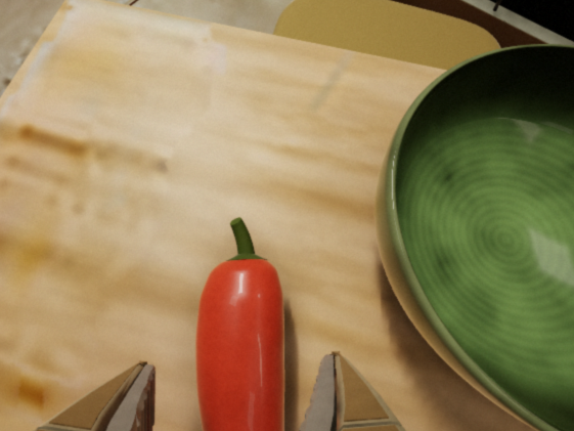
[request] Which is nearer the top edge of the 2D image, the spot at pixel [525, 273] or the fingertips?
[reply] The spot at pixel [525, 273]
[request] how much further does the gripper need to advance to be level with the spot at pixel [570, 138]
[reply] 5.3 cm
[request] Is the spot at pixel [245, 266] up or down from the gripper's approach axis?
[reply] Up
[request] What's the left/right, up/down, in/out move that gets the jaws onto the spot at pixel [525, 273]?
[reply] 16.2 cm right, 3.3 cm up, 4.6 cm forward
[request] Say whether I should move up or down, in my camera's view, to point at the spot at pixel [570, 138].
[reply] Up
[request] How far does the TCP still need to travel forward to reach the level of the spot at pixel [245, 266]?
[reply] 2.2 cm
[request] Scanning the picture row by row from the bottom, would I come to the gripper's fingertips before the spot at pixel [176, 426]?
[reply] No
